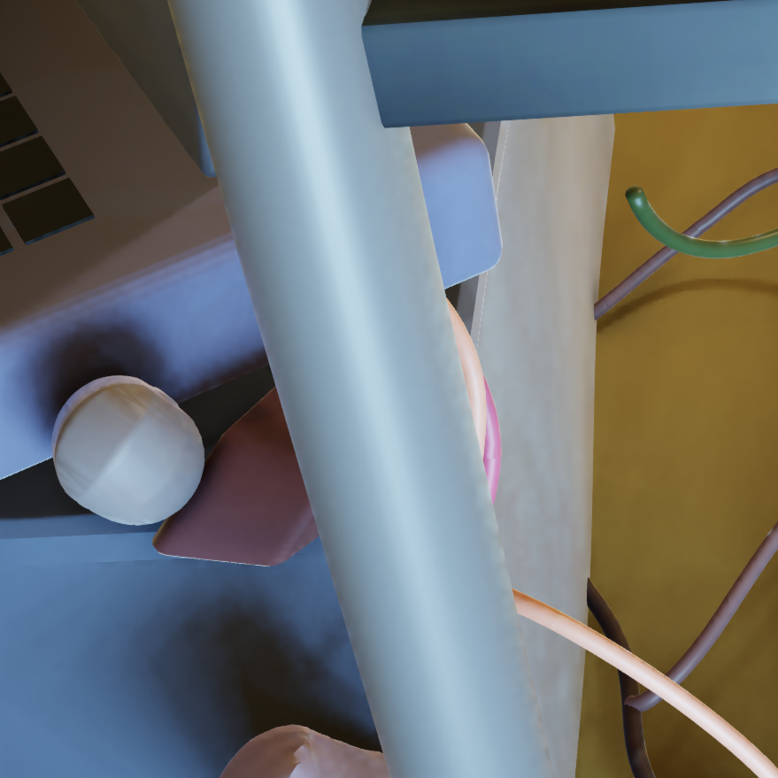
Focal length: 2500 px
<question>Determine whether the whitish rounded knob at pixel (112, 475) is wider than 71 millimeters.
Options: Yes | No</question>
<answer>No</answer>
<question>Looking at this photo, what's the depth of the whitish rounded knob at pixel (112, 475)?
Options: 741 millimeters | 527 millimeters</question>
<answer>527 millimeters</answer>
